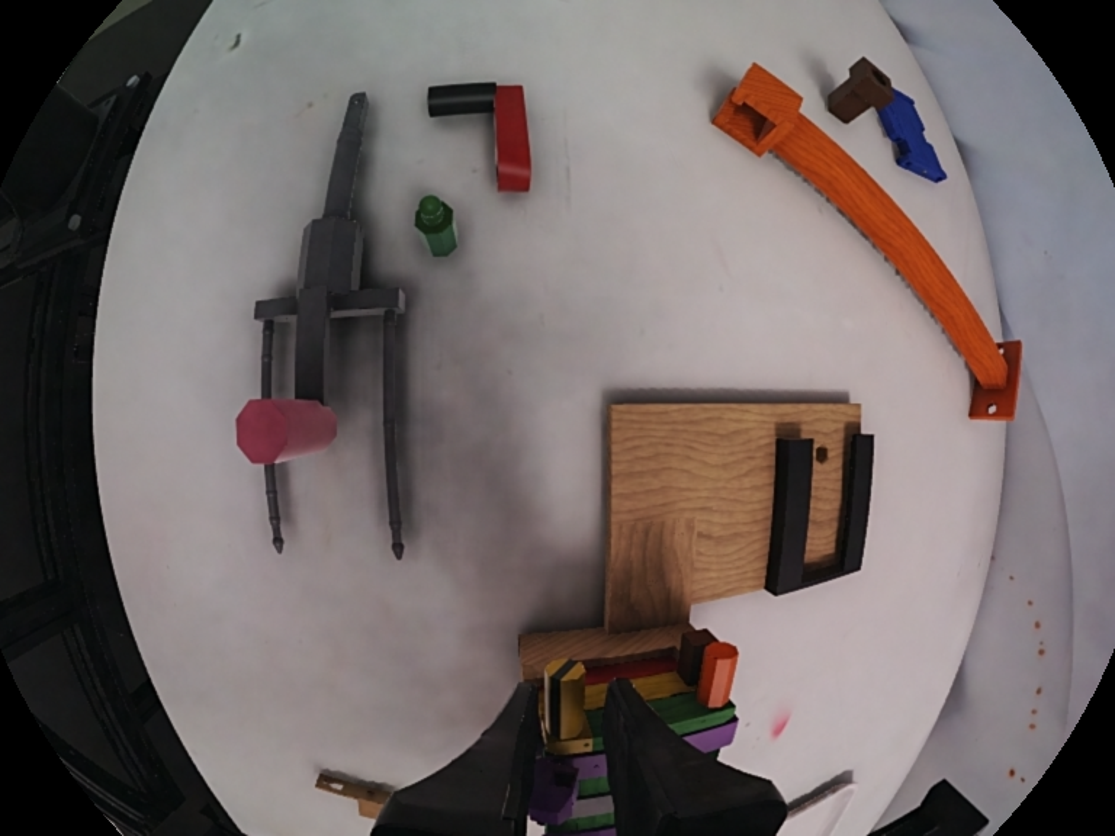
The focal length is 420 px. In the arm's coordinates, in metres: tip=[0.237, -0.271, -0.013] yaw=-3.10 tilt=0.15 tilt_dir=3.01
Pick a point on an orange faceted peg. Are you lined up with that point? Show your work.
Orange faceted peg: pixel (725, 652)
Spot straight below the gripper: (568, 699)
Error right in the picture ≈ 0.054 m
Error up in the picture ≈ 0.012 m
Picture right, in the arm's axes = (cos(yaw), sin(yaw)) = (cos(-3.10), sin(-3.10)) = (-0.999, -0.042)
Picture up, in the arm's axes = (-sin(yaw), cos(yaw)) = (0.042, -0.999)
Move = error right · picture right + error up · picture up = 0.054 · (-0.999, -0.042) + 0.012 · (0.042, -0.999) = (-0.053, -0.014) m
Target = tip + move = (0.237, -0.271) + (-0.053, -0.014) = (0.184, -0.285) m
Length of the move = √((-0.053)² + (-0.014)²) = 0.055 m
Lined up (within 0.02 m)? 0.055 ≥ 0.02, so no
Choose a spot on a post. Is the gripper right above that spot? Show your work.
Post: pixel (758, 125)
Spot straight below the gripper: (568, 699)
Error right in the picture ≈ 0.117 m
Error up in the picture ≈ 0.251 m
Picture right, in the arm's axes = (cos(yaw), sin(yaw)) = (cos(-3.10), sin(-3.10)) = (-0.999, -0.042)
Picture up, in the arm's axes = (-sin(yaw), cos(yaw)) = (0.042, -0.999)
Move = error right · picture right + error up · picture up = 0.117 · (-0.999, -0.042) + 0.251 · (0.042, -0.999) = (-0.106, -0.256) m
Target = tip + move = (0.237, -0.271) + (-0.106, -0.256) = (0.131, -0.527) m
Length of the move = √((-0.106)² + (-0.256)²) = 0.277 m
Lined up (within 0.02 m)? 0.277 ≥ 0.02, so no
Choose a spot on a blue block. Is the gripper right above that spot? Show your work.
Blue block: pixel (926, 164)
Spot straight below the gripper: (568, 699)
Error right in the picture ≈ 0.297 m
Error up in the picture ≈ 0.289 m
Picture right, in the arm's axes = (cos(yaw), sin(yaw)) = (cos(-3.10), sin(-3.10)) = (-0.999, -0.042)
Picture up, in the arm's axes = (-sin(yaw), cos(yaw)) = (0.042, -0.999)
Move = error right · picture right + error up · picture up = 0.297 · (-0.999, -0.042) + 0.289 · (0.042, -0.999) = (-0.285, -0.301) m
Target = tip + move = (0.237, -0.271) + (-0.285, -0.301) = (-0.048, -0.572) m
Length of the move = √((-0.285)² + (-0.301)²) = 0.415 m
Lined up (within 0.02 m)? 0.415 ≥ 0.02, so no
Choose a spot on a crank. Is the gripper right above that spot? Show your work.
Crank: pixel (510, 109)
Spot straight below the gripper: (568, 699)
Error right in the picture ≈ -0.018 m
Error up in the picture ≈ 0.223 m
Picture right, in the arm's axes = (cos(yaw), sin(yaw)) = (cos(-3.10), sin(-3.10)) = (-0.999, -0.042)
Picture up, in the arm's axes = (-sin(yaw), cos(yaw)) = (0.042, -0.999)
Move = error right · picture right + error up · picture up = -0.018 · (-0.999, -0.042) + 0.223 · (0.042, -0.999) = (0.027, -0.222) m
Target = tip + move = (0.237, -0.271) + (0.027, -0.222) = (0.264, -0.493) m
Length of the move = √(0.027² + (-0.222)²) = 0.224 m
Lined up (within 0.02 m)? 0.224 ≥ 0.02, so no
